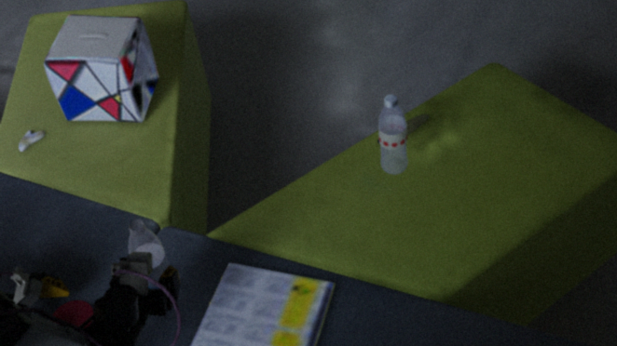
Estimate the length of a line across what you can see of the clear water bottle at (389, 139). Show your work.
True size ≈ 6.4 cm
Edges: (379, 139), (407, 139)
Size in the image = 407 − 379 = 28 px
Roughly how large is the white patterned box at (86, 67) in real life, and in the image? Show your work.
True size ≈ 30.0 cm
Edges: (43, 66), (157, 69)
Size in the image = √((157 − 43)² + (69 − 66)²) = 114 px
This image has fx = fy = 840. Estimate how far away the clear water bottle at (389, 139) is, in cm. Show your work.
Depth = focal length × true size ÷ size in the image = 840 × 6.4 ÷ 28 = 192.0 cm
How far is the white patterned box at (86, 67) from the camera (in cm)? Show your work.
Depth = focal length × true size ÷ size in the image = 840 × 30.0 ÷ 114 = 221.1 cm
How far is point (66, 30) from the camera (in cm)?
212.8
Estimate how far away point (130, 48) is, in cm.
207.5
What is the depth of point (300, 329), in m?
1.685
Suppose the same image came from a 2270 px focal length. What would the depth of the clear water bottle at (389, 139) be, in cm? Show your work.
Depth = focal length × true size ÷ size in the image = 2270 × 6.4 ÷ 28 = 518.9 cm
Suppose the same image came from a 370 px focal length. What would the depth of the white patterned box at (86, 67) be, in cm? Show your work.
Depth = focal length × true size ÷ size in the image = 370 × 30.0 ÷ 114 = 97.4 cm
